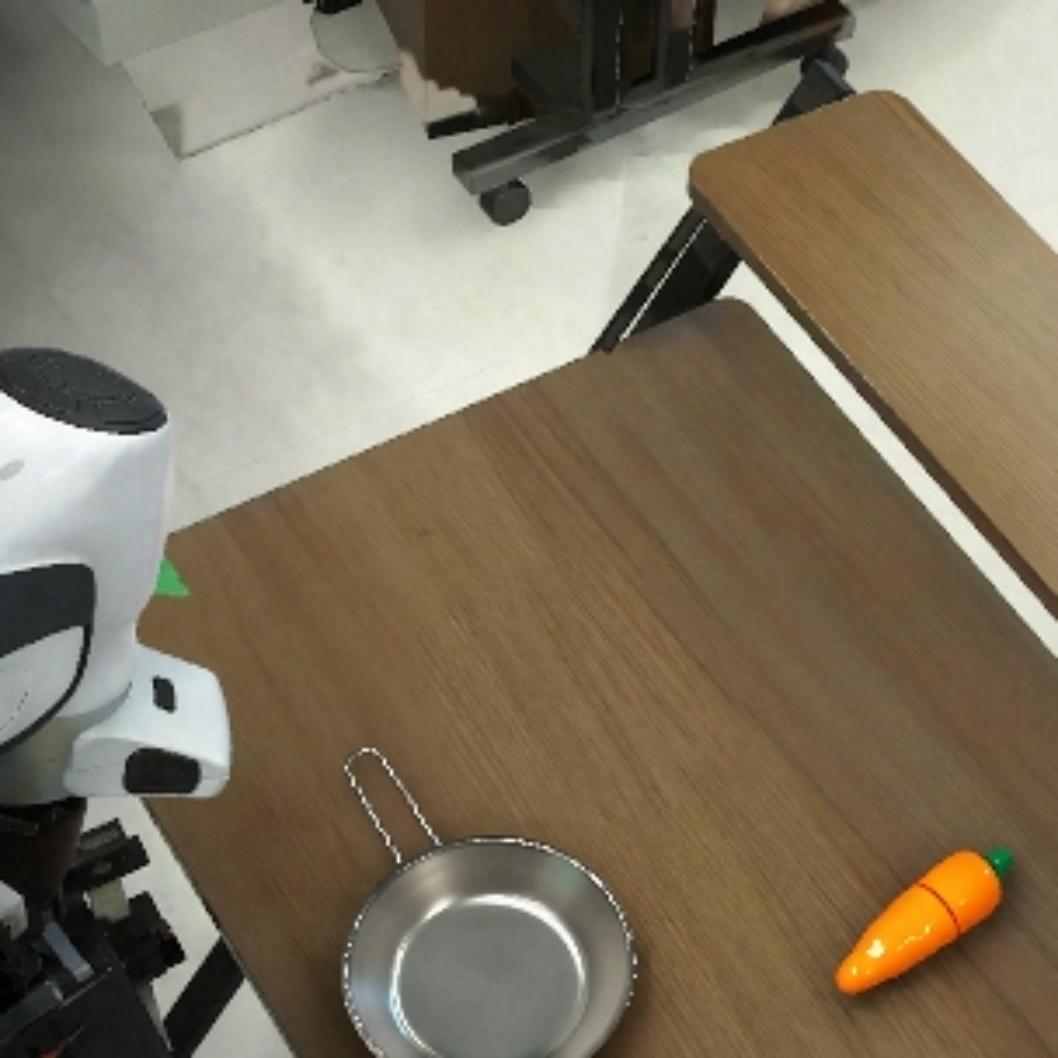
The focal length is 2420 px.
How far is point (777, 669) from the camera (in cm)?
129.5
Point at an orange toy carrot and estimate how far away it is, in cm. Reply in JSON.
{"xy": [976, 896], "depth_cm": 118.8}
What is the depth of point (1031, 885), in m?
1.23
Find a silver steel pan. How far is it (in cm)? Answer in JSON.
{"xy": [468, 906], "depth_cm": 118.6}
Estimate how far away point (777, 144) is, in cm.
136.2
